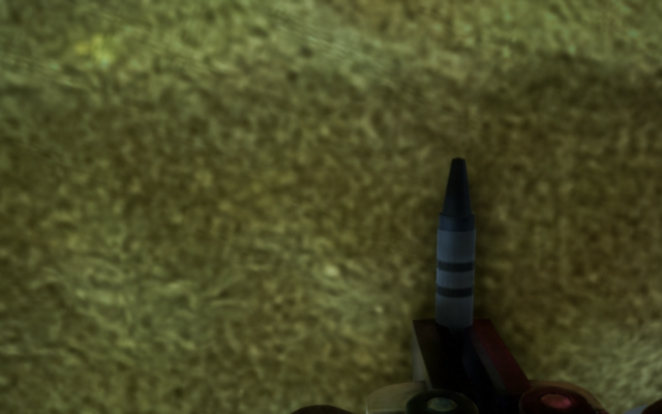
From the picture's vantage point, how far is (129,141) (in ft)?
0.51

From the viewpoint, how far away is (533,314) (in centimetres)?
16.8

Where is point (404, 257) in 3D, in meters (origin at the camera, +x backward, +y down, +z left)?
(-0.166, 0.011, -0.016)

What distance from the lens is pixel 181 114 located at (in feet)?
0.51

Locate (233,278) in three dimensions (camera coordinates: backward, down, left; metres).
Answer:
(-0.166, 0.015, 0.021)

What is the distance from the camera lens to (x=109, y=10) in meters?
0.15

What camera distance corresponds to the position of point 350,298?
6.62 inches

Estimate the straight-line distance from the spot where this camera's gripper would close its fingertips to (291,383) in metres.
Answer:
0.04

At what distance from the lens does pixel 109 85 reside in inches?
6.05

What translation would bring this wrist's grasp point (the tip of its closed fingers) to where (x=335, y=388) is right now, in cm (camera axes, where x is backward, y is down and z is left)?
(0.0, 0.6, 2.6)

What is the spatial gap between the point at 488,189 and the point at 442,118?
0.061 feet

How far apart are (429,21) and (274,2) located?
0.102 ft

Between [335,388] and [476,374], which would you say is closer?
[476,374]

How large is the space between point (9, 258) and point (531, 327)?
112 millimetres

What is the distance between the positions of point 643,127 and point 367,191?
60 millimetres

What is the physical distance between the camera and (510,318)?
0.17m

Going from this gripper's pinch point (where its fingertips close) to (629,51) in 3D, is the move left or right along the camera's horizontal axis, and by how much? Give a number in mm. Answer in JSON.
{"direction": "right", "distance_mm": 34}

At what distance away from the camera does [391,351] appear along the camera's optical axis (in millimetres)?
171

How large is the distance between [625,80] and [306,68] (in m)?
0.07

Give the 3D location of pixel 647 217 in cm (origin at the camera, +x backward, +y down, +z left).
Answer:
(-16.5, 0.2, -6.8)

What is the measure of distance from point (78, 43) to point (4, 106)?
0.02 metres

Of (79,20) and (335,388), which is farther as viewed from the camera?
(335,388)

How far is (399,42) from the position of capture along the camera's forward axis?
0.503ft
